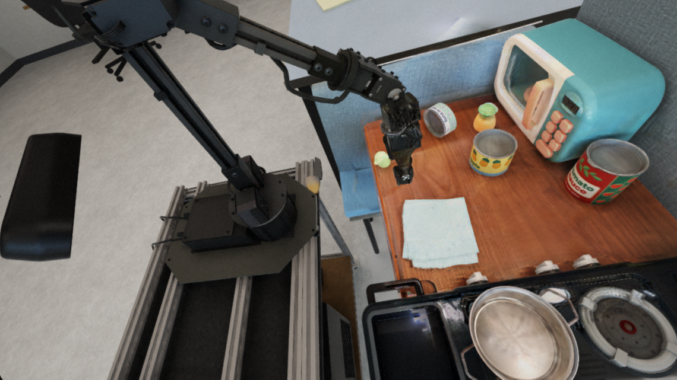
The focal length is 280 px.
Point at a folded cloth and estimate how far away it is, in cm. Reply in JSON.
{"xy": [440, 220], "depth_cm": 47.2}
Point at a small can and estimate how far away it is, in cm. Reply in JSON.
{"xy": [435, 115], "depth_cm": 55.6}
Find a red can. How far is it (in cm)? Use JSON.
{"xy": [609, 179], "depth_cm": 38.1}
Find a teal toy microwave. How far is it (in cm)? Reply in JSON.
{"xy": [611, 98], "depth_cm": 37.3}
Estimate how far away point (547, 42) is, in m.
0.449
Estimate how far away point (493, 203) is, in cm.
47.1
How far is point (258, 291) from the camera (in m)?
0.492
